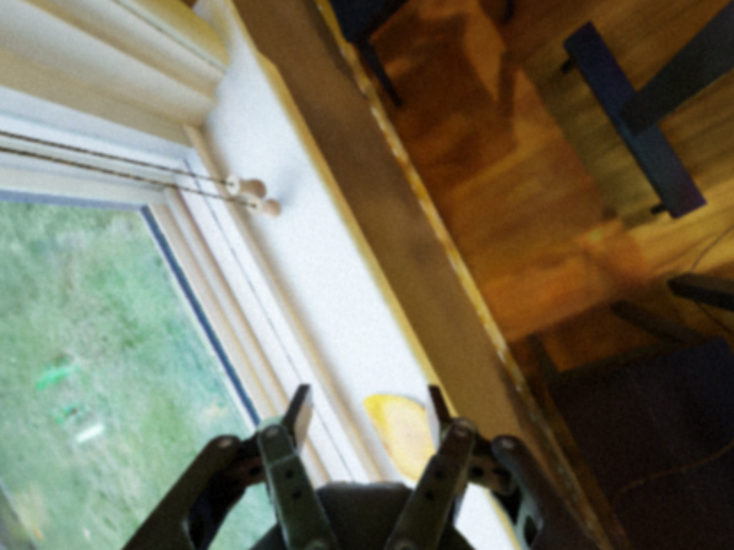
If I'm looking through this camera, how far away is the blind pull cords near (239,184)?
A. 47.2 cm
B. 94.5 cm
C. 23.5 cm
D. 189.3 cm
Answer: C.
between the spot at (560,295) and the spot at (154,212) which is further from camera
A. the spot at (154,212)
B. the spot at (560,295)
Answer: B.
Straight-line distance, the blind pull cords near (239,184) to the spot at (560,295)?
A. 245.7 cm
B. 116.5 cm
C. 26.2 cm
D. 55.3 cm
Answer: B.
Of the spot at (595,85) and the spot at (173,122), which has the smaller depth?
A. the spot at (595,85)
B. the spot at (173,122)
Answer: B.
